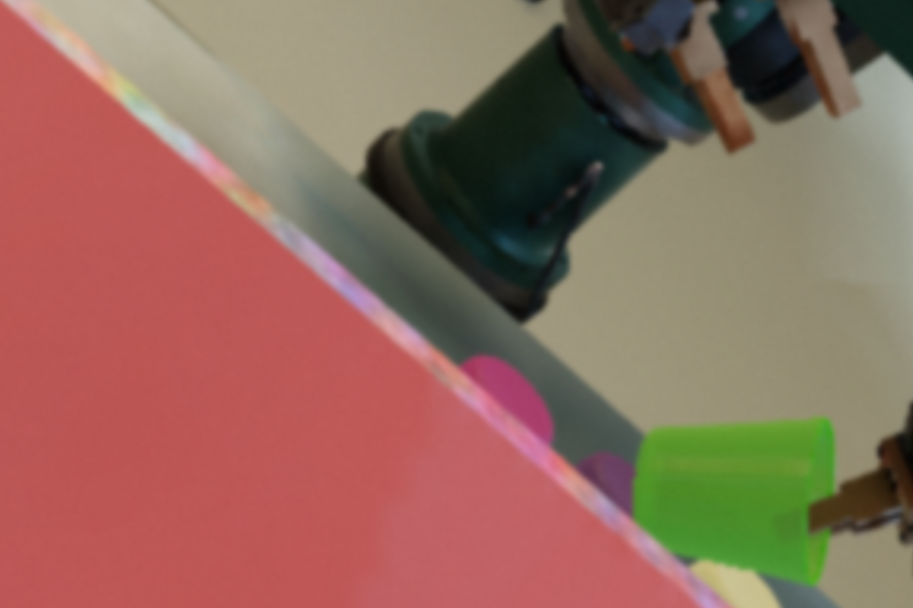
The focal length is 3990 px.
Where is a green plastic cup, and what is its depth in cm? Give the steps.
Pixel: (710, 485)
Edges: (733, 423), (733, 566)
Apparent size = 566 - 423 = 143 px
True size: about 6.6 cm
Depth = focal length * true size / apparent size = 3990 * 6.6 / 143 = 184.2 cm
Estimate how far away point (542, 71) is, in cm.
236.5
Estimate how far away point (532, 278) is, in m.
2.405
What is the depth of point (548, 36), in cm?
237.8
